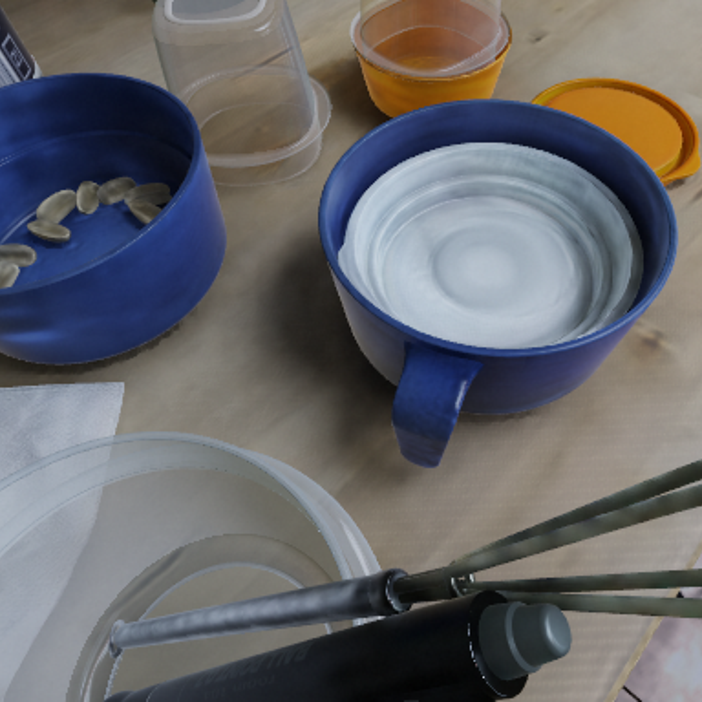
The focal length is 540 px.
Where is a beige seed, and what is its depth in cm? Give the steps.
Pixel: (105, 196)
Endpoints: (99, 199), (135, 181)
Size in the image = sqrt((135 - 99)**2 + (199 - 181)**2) = 40 px
Physical size ~ 1.7 cm
Depth = focal length * physical size / size in the image = 540 * 1.7 / 40 = 22.9 cm
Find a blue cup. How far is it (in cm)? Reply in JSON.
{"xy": [481, 382], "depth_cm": 15.1}
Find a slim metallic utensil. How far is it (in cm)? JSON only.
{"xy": [393, 589], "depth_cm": 7.6}
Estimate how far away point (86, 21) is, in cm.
32.1
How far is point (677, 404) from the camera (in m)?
0.182
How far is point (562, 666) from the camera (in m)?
0.143
